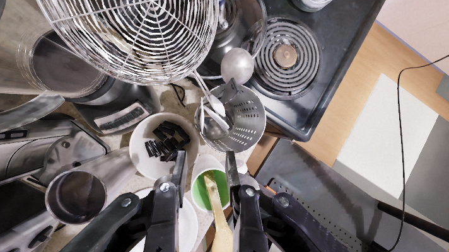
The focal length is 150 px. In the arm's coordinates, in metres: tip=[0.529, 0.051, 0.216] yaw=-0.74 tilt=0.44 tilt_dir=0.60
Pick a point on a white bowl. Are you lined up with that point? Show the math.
White bowl: pixel (158, 167)
Spot straight below the gripper: (196, 134)
Offset right in the image ≈ -0.092 m
Offset up in the image ≈ -0.086 m
Image right, in the arm's axes = (cos(yaw), sin(yaw)) = (cos(-0.74), sin(-0.74)) = (0.738, -0.674)
Image up, in the arm's axes = (-sin(yaw), cos(yaw)) = (0.674, 0.738)
Move = offset right · image right + offset up · image up = -0.092 · (0.738, -0.674) + (-0.086) · (0.674, 0.738) = (-0.126, -0.001) m
New position = tip + move = (0.529, 0.051) + (-0.126, -0.001) = (0.403, 0.050) m
Length of the move = √((-0.126)² + (-0.001)²) = 0.126 m
Lined up (within 0.02 m)? 0.126 ≥ 0.02, so no
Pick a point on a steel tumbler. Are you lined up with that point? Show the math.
Steel tumbler: pixel (79, 205)
Spot straight below the gripper: (196, 134)
Offset right in the image ≈ -0.193 m
Offset up in the image ≈ -0.106 m
Image right, in the arm's axes = (cos(yaw), sin(yaw)) = (cos(-0.74), sin(-0.74)) = (0.738, -0.674)
Image up, in the arm's axes = (-sin(yaw), cos(yaw)) = (0.674, 0.738)
Move = offset right · image right + offset up · image up = -0.193 · (0.738, -0.674) + (-0.106) · (0.674, 0.738) = (-0.214, 0.052) m
New position = tip + move = (0.529, 0.051) + (-0.214, 0.052) = (0.315, 0.103) m
Length of the move = √((-0.214)² + 0.052²) = 0.220 m
Lined up (within 0.02 m)? 0.220 ≥ 0.02, so no
